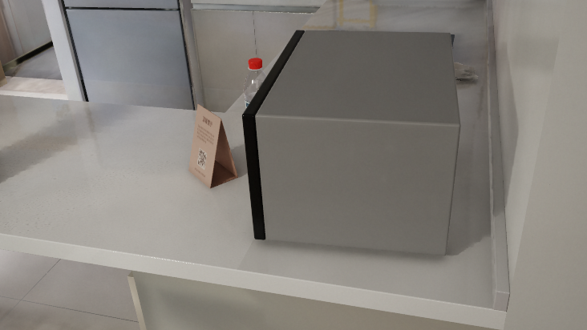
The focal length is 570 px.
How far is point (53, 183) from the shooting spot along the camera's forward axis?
127.2cm

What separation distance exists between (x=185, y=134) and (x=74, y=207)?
35.7cm

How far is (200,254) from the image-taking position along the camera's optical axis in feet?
3.387

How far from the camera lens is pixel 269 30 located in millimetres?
2715

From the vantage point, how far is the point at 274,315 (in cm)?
104.4

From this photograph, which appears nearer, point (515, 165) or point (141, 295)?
point (515, 165)

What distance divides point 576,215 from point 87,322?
71.07 inches

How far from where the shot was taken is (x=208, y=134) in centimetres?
120.9

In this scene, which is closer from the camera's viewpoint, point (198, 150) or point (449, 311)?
point (449, 311)

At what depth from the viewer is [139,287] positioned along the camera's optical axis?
110.7cm

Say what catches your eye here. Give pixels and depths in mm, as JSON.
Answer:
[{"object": "microwave", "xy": [310, 127], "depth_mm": 904}, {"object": "sign", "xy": [209, 135], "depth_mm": 1207}]

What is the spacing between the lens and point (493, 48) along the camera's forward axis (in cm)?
178.4

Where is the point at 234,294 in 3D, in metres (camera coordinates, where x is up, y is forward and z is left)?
(-0.235, 1.044, 0.107)

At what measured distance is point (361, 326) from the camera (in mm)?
998

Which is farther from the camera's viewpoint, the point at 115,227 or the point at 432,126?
the point at 115,227

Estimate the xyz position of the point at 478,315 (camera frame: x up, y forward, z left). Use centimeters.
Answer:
(-23.5, 89.5, -28.9)

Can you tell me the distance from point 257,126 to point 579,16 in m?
0.483

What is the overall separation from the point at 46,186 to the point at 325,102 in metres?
0.691
